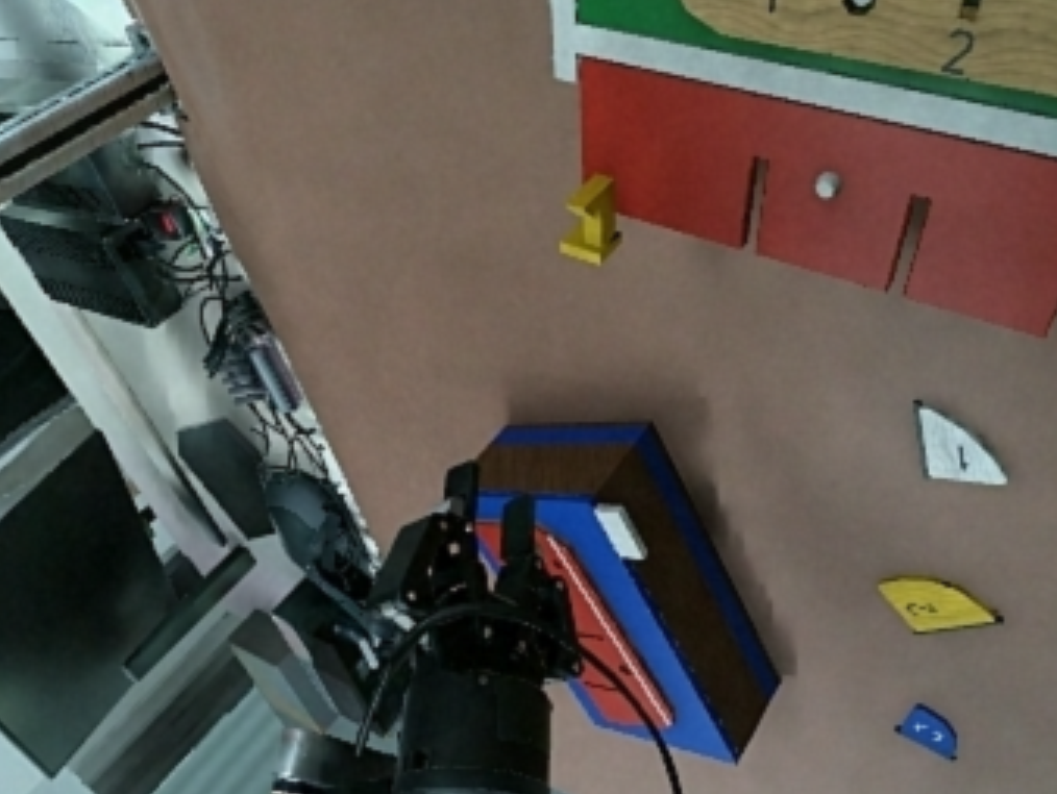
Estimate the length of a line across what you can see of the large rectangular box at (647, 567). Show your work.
Physical span ≈ 35.8 cm
Edges: (528, 425), (765, 709)
Span in pixels = √((765 - 528)² + (709 - 425)²) = 370 px
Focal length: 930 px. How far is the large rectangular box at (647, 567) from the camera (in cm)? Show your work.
Depth = focal length · physical span / span in pixels = 930 · 35.8 / 370 = 90.0 cm
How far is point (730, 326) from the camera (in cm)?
65.8
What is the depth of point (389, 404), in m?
1.00
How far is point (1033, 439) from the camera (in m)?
0.58
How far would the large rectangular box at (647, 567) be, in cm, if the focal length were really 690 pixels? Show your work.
Depth = focal length · physical span / span in pixels = 690 · 35.8 / 370 = 66.8 cm
